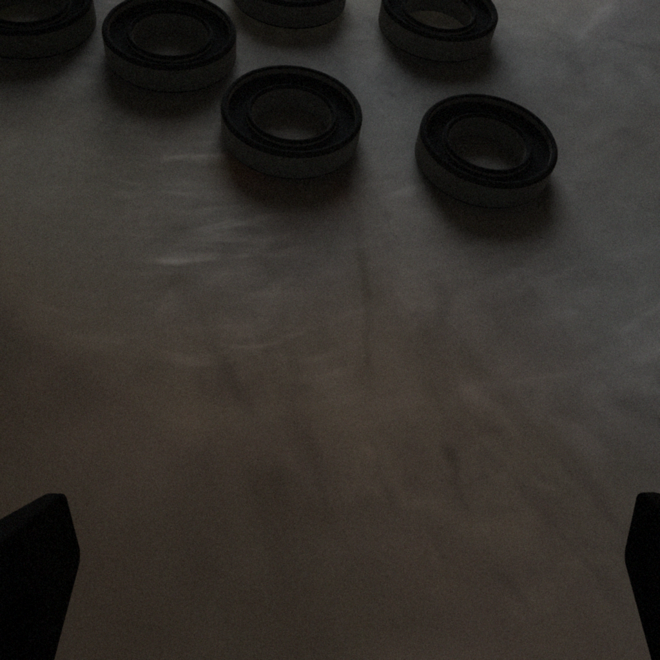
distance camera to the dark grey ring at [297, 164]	34.9 cm.
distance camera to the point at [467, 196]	35.7 cm.
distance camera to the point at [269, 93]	37.8 cm.
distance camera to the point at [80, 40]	39.9 cm.
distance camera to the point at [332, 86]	38.5 cm.
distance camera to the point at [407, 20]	43.4 cm.
